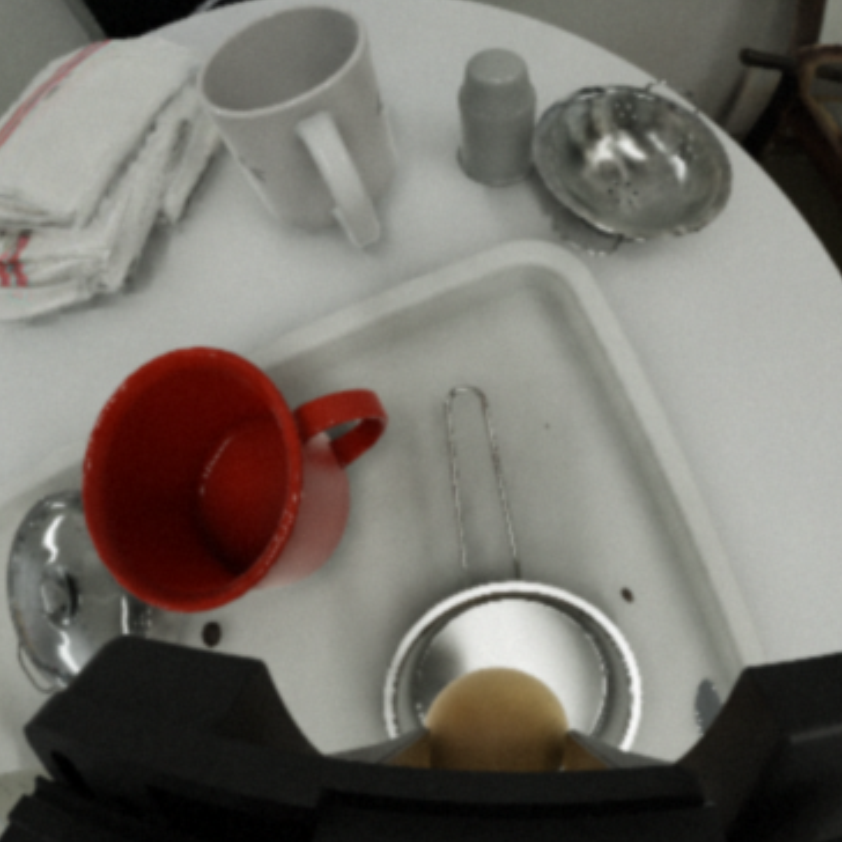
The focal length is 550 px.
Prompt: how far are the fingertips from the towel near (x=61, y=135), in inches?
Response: I estimate 14.0 inches.

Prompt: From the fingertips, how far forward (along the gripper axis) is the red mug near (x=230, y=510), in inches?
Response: 4.1 inches from the fingertips.

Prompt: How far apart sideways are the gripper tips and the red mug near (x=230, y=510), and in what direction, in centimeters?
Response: 12.7 centimeters to the left or so.

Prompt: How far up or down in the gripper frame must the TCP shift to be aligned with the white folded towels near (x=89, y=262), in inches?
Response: Move 5.4 inches up.

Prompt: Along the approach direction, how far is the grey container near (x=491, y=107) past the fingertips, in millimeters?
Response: Approximately 157 millimeters.

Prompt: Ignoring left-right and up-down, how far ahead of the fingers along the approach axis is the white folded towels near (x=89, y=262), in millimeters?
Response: Roughly 128 millimeters.

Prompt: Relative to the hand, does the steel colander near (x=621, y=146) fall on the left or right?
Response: Going by the photo, right.

